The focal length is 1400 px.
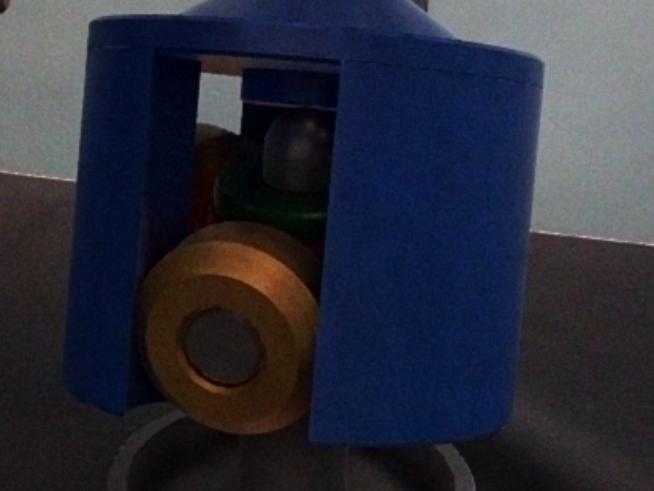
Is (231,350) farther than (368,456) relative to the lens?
No

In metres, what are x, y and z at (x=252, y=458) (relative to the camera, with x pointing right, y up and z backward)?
(-0.011, -0.030, -0.199)

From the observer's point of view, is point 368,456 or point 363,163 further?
point 368,456

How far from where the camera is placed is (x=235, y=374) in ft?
0.551

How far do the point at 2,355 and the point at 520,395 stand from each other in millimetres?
162

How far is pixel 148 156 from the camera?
17.4 cm

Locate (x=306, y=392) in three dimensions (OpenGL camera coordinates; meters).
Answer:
(-0.002, -0.017, -0.167)

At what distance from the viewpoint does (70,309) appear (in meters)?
0.184

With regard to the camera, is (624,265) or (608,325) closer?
(608,325)

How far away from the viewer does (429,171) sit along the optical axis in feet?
0.544

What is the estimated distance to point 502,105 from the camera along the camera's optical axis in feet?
0.565

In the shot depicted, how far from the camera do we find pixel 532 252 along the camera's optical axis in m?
0.541

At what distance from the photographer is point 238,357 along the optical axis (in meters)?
0.167

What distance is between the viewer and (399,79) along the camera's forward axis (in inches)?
6.42

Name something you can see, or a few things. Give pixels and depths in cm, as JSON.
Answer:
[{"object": "roller", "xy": [269, 296], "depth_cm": 16.3}, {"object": "spider", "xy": [208, 344], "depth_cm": 16.8}, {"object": "tulip joint housing", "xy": [474, 138], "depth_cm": 16.9}]

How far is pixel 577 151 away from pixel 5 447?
0.271 m

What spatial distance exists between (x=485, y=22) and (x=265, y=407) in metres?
0.402

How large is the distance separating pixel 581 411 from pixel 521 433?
3.5 centimetres
